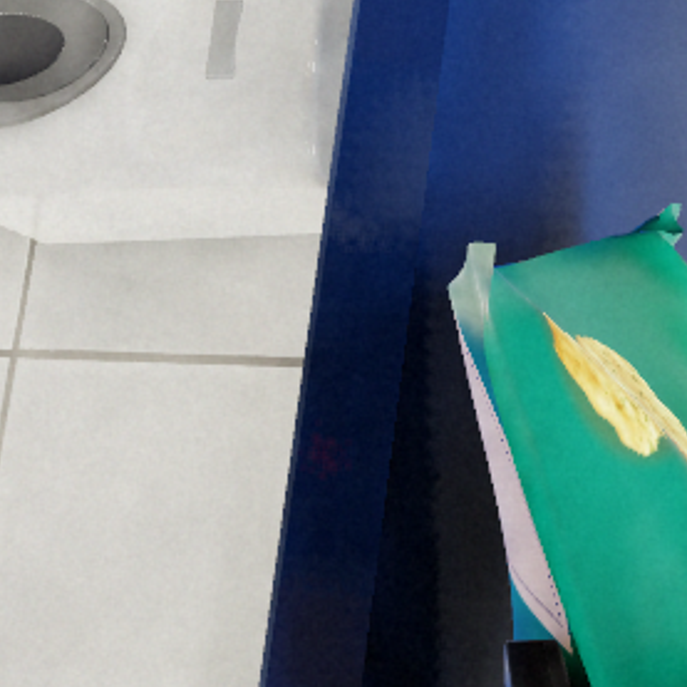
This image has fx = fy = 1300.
Find the distance between the wall-mounted dispenser near (45, 33) and the camera. In cm, please. Answer in JSON.

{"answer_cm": 63.1}

What's the length of the vector from the spot at pixel (293, 611) to the wall-mounted dispenser near (45, 33)? In cm, please. Answer in JSON.

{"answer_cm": 47.6}

Distance, the spot at pixel (336, 668) to the spot at pixel (58, 539)? In cm, please. Answer in JSON.

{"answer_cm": 51.8}

